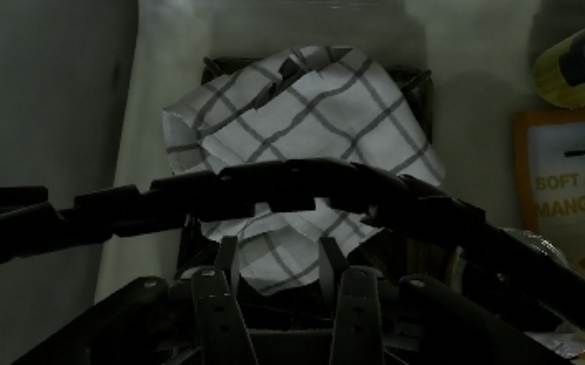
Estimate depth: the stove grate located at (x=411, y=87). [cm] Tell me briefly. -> Around 32.3 cm.
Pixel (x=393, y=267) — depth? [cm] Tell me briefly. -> Looks like 37.7 cm.
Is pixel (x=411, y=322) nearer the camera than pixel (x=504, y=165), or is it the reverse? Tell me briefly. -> Pixel (x=411, y=322).
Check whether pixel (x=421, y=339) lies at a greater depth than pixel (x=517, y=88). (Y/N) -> N
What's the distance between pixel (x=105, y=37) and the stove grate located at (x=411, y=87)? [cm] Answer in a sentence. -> They're about 29.8 cm apart.
